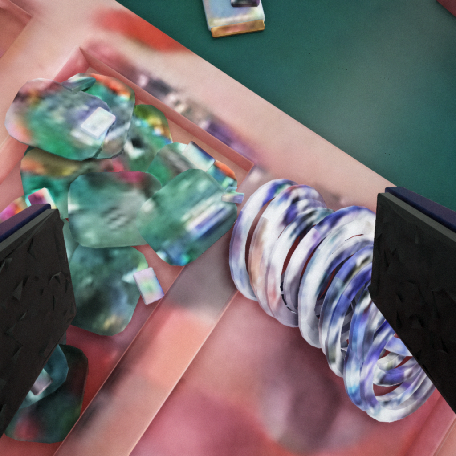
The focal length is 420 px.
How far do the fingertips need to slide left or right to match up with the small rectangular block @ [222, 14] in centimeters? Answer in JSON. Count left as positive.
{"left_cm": -0.3}
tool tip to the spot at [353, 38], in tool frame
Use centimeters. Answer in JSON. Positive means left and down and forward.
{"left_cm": -6.7, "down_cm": -5.8, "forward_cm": 13.6}
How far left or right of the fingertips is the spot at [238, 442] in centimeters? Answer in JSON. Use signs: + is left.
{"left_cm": -0.7}
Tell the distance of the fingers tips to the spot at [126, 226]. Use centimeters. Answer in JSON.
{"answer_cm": 7.7}
